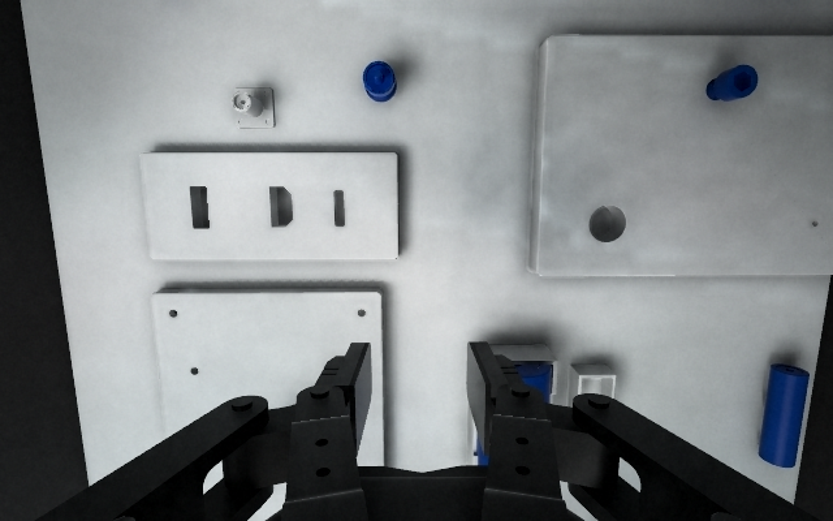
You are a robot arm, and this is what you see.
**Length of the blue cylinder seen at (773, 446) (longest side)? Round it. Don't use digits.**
five centimetres

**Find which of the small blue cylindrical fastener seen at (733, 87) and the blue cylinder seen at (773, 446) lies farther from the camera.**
the blue cylinder

